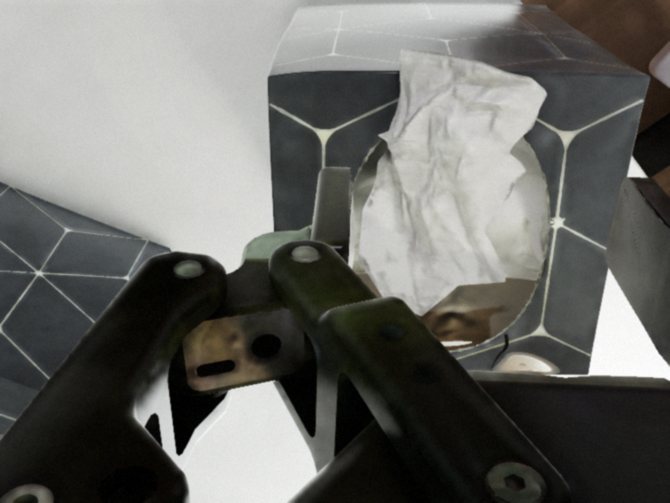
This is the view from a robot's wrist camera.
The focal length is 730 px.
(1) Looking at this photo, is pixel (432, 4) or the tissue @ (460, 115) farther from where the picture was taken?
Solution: pixel (432, 4)
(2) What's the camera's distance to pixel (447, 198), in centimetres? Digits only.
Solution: 22.7
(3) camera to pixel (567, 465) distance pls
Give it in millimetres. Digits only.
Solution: 84
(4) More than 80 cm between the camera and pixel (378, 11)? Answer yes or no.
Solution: no
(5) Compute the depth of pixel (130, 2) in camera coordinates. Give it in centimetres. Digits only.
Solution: 33.5
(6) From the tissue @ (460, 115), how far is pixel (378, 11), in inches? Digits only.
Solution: 5.0
